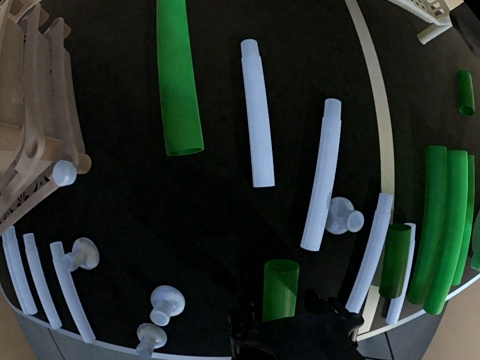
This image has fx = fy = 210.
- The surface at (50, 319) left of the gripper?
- yes
